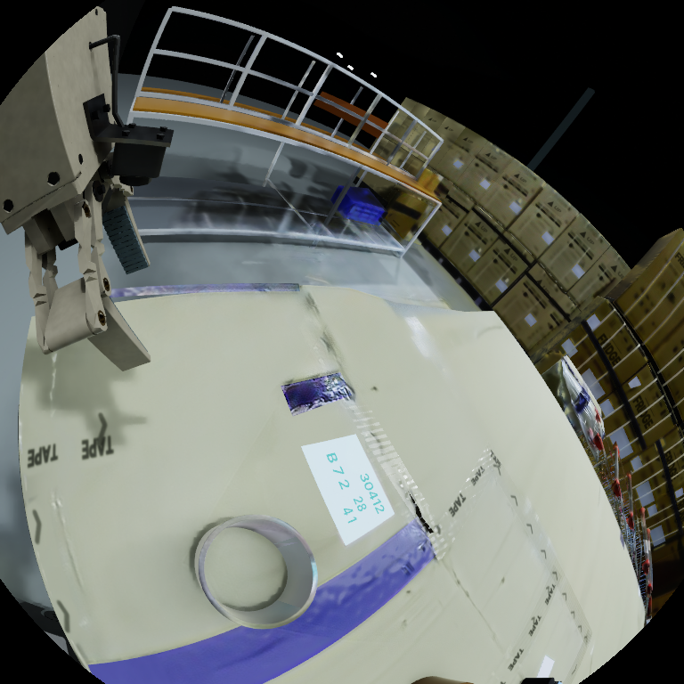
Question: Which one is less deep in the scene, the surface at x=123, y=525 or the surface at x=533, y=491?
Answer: the surface at x=123, y=525

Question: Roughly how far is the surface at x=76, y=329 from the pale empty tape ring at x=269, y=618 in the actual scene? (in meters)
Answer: approximately 0.211 m

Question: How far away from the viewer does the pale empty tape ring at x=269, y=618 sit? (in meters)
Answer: approximately 0.129 m

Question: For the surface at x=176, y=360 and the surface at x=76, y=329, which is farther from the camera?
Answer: the surface at x=176, y=360

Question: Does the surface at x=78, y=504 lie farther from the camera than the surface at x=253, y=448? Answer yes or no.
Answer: no

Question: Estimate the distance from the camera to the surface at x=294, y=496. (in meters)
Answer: approximately 0.244 m

